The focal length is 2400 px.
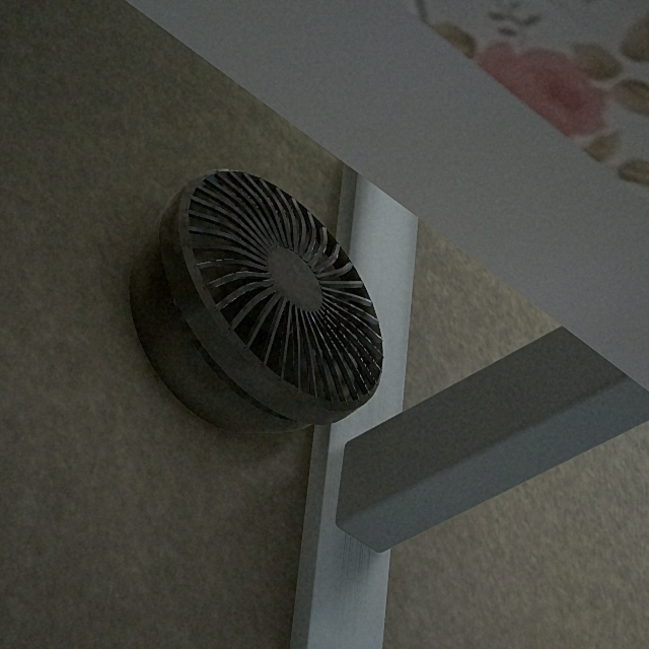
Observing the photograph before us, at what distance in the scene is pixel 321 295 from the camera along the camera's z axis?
1772mm

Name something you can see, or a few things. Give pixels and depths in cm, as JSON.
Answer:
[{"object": "fan", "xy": [259, 267], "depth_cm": 172.7}]

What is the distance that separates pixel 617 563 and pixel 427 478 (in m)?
0.408

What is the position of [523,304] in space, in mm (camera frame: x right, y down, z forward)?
(176, -18, 2124)

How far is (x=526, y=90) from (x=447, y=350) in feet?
3.444

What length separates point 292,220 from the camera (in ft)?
5.896

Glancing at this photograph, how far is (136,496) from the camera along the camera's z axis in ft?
5.492

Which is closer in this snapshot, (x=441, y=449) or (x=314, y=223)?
(x=441, y=449)

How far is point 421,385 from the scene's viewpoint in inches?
77.37

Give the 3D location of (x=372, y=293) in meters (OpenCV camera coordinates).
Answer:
(0.038, -0.025, 1.914)

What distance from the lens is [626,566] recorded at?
2.067 metres

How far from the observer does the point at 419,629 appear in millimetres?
1833

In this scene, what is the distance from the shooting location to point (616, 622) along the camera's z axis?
2.021 m

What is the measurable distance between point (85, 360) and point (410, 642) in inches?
13.43

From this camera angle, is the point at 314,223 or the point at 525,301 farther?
the point at 525,301

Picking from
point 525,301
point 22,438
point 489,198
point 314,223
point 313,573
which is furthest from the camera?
point 525,301

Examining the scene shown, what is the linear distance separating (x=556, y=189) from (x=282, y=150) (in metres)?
0.965

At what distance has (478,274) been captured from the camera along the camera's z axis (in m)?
2.093
